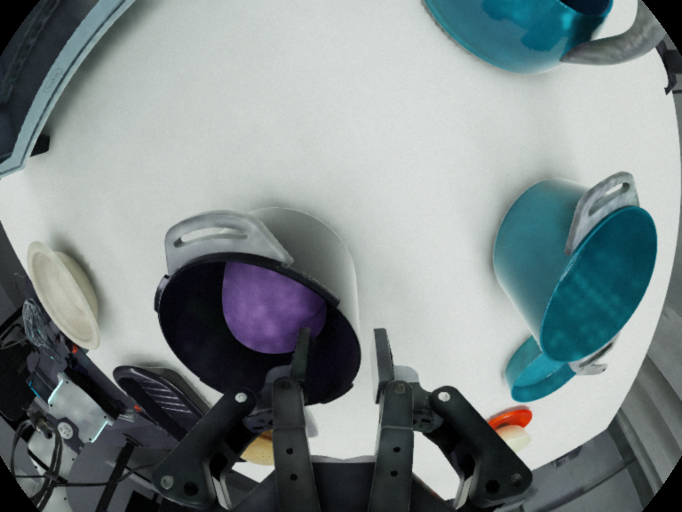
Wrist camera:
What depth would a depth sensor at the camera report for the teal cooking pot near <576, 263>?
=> ~18.2 cm.
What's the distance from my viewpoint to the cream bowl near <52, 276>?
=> ~22.2 cm.
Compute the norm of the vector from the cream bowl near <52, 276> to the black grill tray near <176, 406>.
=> ~26.9 cm.
